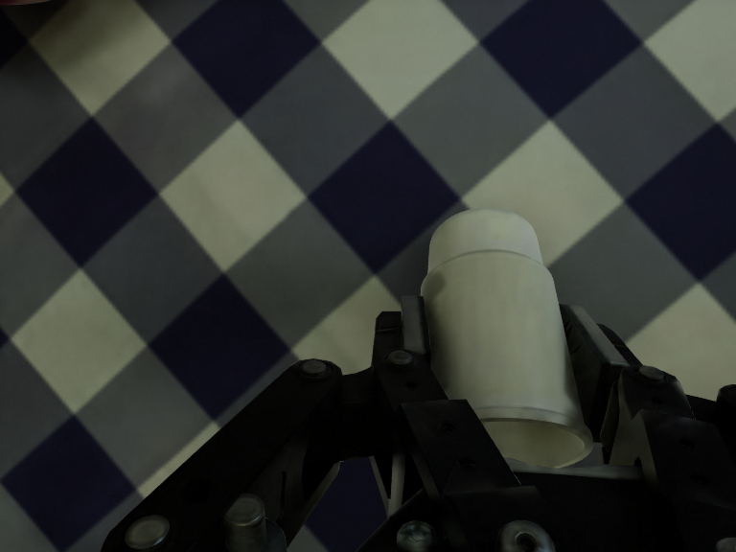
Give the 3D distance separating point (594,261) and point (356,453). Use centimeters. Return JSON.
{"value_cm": 13.4}
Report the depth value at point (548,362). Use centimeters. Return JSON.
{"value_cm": 13.5}
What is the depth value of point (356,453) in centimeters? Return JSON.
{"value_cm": 11.8}
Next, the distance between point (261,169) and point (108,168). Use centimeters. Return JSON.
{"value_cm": 6.2}
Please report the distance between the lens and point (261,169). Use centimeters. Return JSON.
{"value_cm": 22.1}
